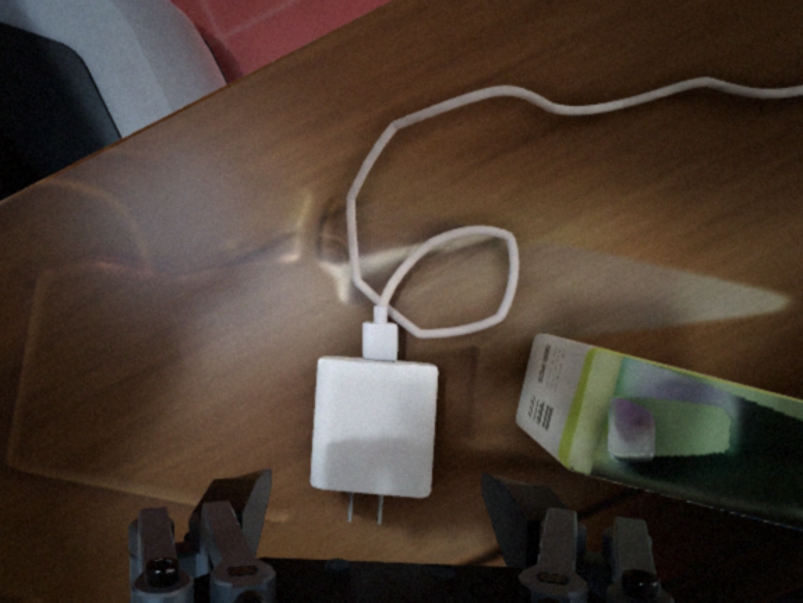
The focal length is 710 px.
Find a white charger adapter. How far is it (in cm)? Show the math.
Pixel: (358, 395)
Endpoints: (370, 493), (378, 360)
Apparent size = √((378 − 370)² + (493 − 360)²) = 133 px
Actual size ≈ 5.5 cm
Depth = focal length × actual size ÷ apparent size = 710 × 5.5 ÷ 133 = 29.4 cm
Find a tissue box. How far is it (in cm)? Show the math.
Pixel: (621, 437)
Endpoints: (682, 499), (714, 377)
Apparent size = √((714 − 682)² + (499 − 377)²) = 126 px
Actual size ≈ 4.3 cm
Depth = focal length × actual size ÷ apparent size = 710 × 4.3 ÷ 126 = 24.2 cm
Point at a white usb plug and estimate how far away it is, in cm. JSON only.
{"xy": [375, 337], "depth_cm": 29.6}
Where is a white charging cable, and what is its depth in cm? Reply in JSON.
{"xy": [754, 91], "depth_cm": 29.3}
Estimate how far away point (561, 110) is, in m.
0.290
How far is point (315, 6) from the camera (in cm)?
100.6
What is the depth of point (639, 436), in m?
0.227
